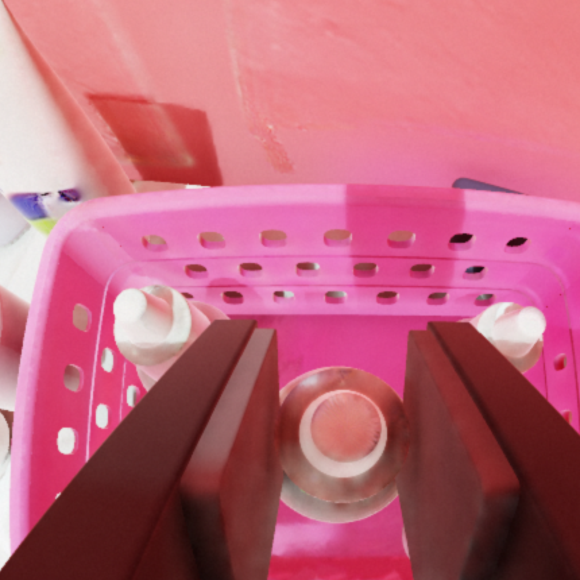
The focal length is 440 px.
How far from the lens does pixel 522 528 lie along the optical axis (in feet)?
0.08

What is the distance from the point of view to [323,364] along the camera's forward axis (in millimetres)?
145

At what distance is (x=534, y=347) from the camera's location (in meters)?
0.09

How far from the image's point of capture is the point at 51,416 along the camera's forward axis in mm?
96

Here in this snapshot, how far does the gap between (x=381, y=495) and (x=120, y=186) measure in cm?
12.0

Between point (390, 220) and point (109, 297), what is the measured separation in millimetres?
84

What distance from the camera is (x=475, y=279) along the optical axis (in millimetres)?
128

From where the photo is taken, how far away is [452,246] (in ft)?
0.38

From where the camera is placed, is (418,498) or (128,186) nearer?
(418,498)

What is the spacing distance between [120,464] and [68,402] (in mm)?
88

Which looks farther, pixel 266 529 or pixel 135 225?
pixel 135 225

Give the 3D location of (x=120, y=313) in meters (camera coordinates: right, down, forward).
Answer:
(-0.031, 0.004, 0.078)

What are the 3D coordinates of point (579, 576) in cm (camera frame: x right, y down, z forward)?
(1.6, 1.5, 1.7)

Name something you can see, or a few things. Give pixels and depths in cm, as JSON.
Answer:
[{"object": "white ointment tube", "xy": [11, 76], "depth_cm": 7.7}]

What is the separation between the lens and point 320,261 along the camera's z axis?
0.12 m

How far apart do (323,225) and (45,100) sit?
2.99 inches

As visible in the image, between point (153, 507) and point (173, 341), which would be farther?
point (173, 341)

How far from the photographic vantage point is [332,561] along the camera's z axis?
0.12m
